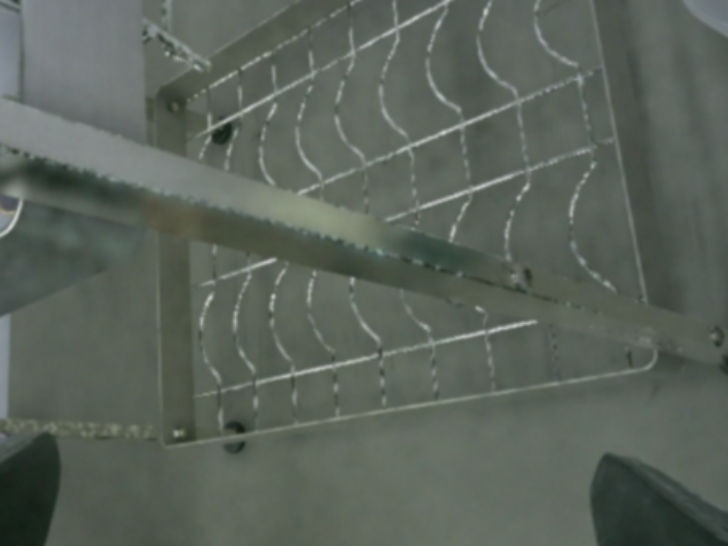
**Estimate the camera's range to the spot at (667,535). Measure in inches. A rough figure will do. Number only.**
5

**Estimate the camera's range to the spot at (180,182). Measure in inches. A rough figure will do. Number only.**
7

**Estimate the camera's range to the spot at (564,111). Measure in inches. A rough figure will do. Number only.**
20

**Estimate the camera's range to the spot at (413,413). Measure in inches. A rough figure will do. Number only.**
19

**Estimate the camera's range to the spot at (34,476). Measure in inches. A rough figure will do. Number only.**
5

